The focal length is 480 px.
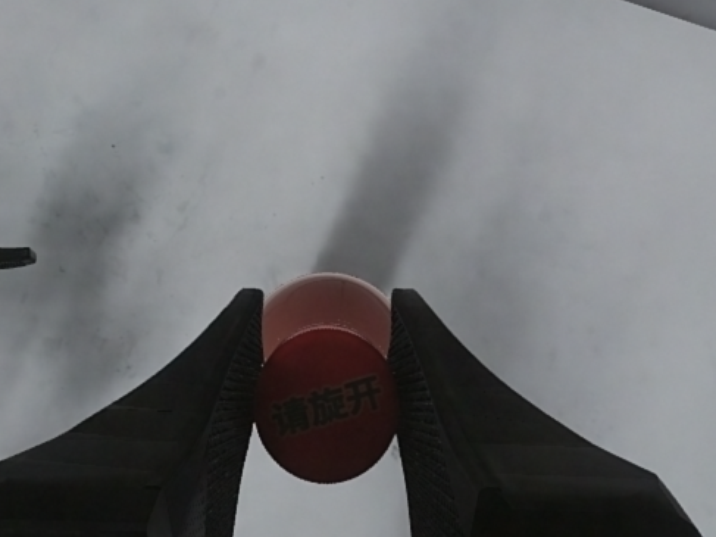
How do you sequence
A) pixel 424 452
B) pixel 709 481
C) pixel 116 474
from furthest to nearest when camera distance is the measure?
pixel 709 481 > pixel 424 452 > pixel 116 474

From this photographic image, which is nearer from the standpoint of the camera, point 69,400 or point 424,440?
point 424,440

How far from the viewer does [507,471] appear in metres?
0.058

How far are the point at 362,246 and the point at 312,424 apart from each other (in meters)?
0.295

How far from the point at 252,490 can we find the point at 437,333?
33.6cm

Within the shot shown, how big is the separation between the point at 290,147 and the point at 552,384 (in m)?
0.279

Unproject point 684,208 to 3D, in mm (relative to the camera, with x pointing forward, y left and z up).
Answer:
(403, -262, 51)

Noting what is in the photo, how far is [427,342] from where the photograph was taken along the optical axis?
0.305 feet

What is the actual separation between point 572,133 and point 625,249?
0.336 ft

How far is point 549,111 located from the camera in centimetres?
39.9

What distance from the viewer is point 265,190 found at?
0.385 m

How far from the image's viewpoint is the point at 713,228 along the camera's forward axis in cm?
40.3

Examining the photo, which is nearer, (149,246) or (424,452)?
(424,452)

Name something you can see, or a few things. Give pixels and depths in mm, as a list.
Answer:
- red bottle cap (334, 406): 99 mm

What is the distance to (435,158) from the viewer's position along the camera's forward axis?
15.48 inches

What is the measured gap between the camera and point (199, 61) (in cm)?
38.5

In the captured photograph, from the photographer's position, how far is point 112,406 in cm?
7.0

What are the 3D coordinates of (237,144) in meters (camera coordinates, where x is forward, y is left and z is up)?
(0.385, 0.102, 0.105)
